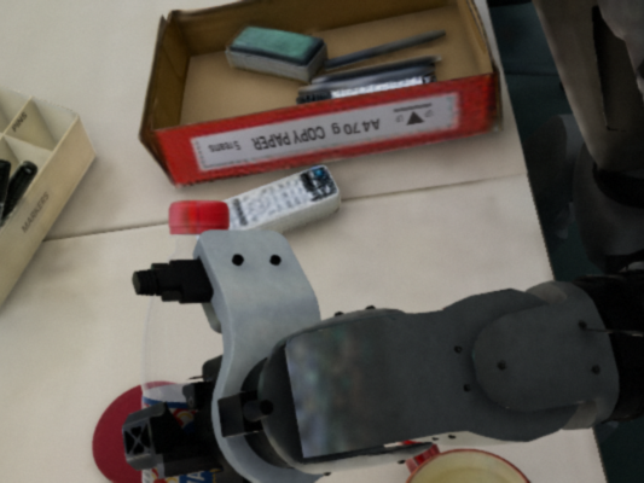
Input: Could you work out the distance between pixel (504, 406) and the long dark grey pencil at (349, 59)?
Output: 63.9 centimetres.
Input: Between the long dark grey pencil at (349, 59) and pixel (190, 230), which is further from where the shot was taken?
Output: The long dark grey pencil at (349, 59).
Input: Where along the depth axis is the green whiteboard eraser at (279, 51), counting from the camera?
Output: 86.1 centimetres.
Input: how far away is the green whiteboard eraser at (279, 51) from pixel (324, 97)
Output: 8.5 centimetres.
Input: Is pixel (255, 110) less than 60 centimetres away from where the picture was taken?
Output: No.
